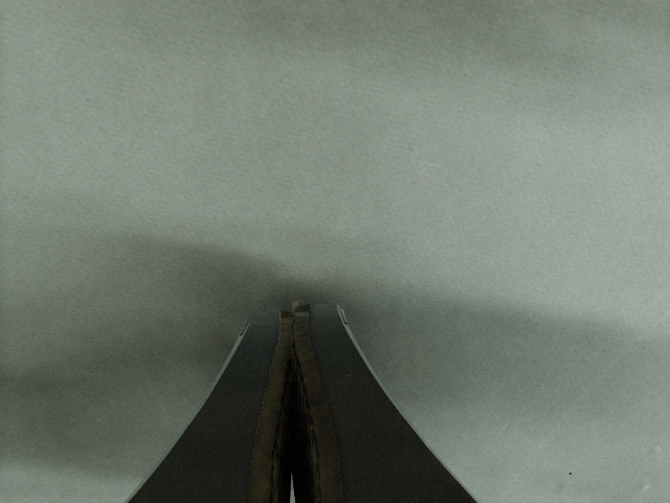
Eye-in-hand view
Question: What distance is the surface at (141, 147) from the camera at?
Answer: The depth at the surface at (141, 147) is 0.091 m.

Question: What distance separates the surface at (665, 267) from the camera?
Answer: In this image, the depth of the surface at (665, 267) is roughly 0.107 m.

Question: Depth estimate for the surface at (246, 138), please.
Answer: From the lens, the surface at (246, 138) is about 0.091 m away.

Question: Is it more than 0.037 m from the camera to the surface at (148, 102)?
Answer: yes

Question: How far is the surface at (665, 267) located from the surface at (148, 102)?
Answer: Going straight from the surface at (665, 267) to the surface at (148, 102) covers 0.092 m.

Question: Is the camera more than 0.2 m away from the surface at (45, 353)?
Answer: no

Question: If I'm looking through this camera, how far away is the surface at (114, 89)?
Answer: The surface at (114, 89) has a depth from the camera of 0.087 m.

